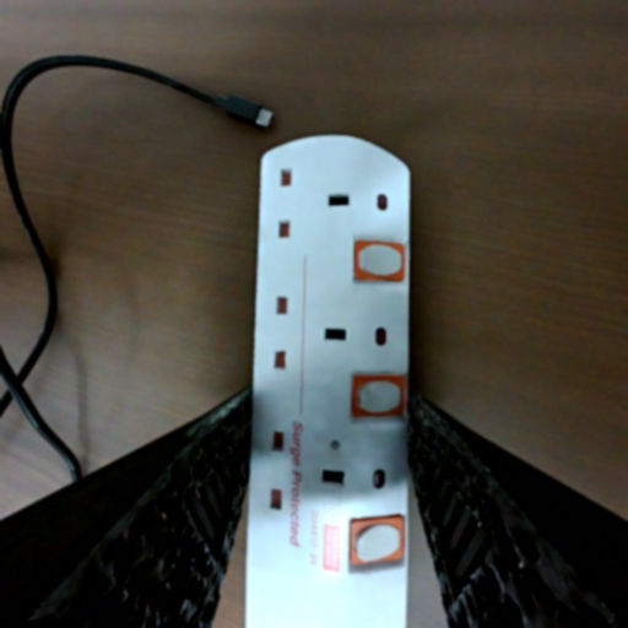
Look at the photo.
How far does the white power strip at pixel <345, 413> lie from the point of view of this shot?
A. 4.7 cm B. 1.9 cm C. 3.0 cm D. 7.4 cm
D. 7.4 cm
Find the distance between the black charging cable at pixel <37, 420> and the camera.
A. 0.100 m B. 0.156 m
A. 0.100 m
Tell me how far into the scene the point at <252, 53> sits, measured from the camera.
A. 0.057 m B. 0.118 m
B. 0.118 m
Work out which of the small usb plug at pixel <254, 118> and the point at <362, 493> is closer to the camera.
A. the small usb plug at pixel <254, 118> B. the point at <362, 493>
B. the point at <362, 493>
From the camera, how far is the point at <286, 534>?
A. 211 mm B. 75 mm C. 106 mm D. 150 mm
B. 75 mm
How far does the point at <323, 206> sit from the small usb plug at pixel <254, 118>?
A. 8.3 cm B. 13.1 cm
A. 8.3 cm
